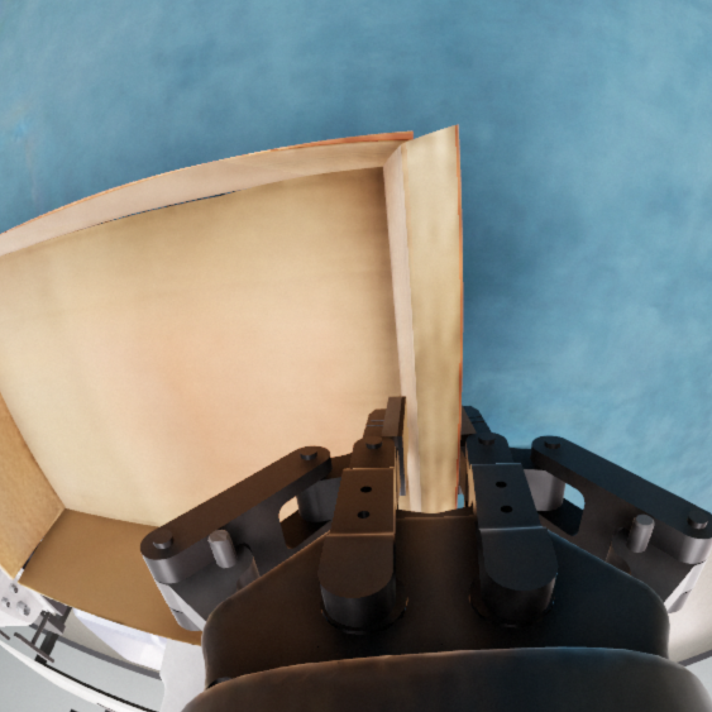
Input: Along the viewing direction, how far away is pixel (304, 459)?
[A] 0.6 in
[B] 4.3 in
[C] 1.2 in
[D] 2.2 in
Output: B
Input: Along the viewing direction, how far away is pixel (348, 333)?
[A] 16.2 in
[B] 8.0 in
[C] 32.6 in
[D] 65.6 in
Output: B
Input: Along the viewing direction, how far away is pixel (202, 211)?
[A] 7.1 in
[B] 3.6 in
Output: A
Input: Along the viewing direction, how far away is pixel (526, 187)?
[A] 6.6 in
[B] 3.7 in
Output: A
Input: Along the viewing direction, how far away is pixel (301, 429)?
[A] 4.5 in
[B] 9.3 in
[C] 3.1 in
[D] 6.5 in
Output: B
